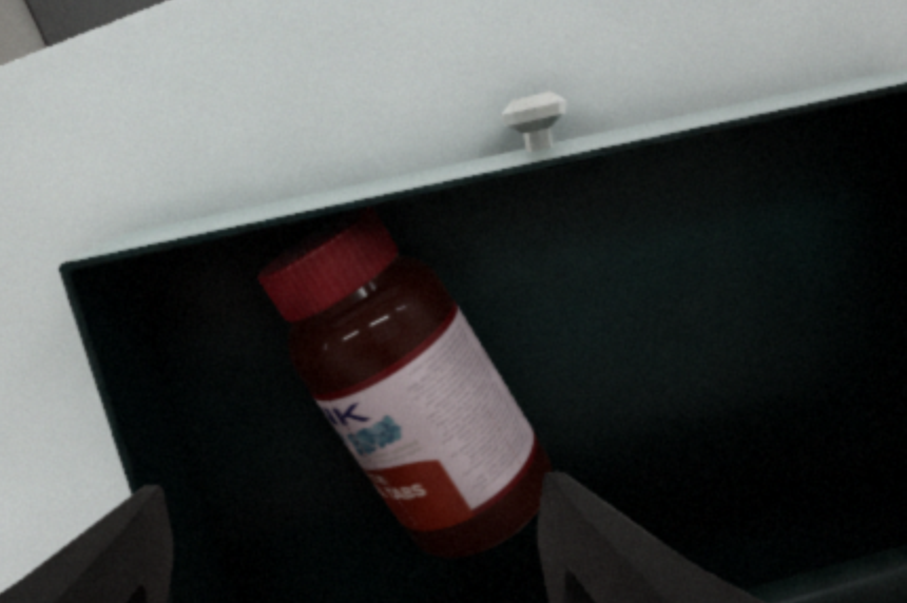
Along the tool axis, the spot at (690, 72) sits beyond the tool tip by five inches.
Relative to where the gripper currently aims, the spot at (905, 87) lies five inches to the right and two inches up.
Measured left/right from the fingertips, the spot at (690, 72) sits four inches to the right.
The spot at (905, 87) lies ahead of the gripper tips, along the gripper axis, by three inches.
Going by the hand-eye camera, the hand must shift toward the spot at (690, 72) up.
